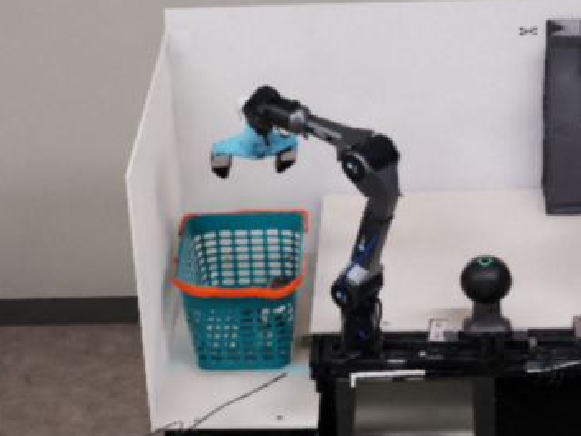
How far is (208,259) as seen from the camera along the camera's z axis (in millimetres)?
4869

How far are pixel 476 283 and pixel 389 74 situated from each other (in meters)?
0.689

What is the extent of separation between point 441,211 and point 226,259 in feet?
1.667

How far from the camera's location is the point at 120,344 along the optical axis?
5852 mm

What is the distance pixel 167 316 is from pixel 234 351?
0.512ft

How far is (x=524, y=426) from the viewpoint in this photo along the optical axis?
423.2cm

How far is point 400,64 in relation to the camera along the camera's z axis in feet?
15.233

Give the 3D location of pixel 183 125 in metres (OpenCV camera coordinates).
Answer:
(-0.232, -0.200, 4.736)

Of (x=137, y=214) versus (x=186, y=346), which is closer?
(x=137, y=214)

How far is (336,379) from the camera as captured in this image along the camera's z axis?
4186 mm

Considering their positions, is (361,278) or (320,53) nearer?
(361,278)

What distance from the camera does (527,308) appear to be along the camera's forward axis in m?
4.296

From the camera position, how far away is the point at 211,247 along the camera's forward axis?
4671 mm

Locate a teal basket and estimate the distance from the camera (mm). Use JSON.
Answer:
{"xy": [196, 295], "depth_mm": 4319}

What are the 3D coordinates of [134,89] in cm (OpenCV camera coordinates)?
(-40.3, -33.1, 564.0)

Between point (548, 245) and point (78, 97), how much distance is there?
1615mm

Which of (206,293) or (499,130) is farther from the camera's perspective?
(499,130)

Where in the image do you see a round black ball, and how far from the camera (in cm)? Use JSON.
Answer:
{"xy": [491, 287], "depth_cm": 413.2}

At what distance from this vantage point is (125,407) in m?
5.568
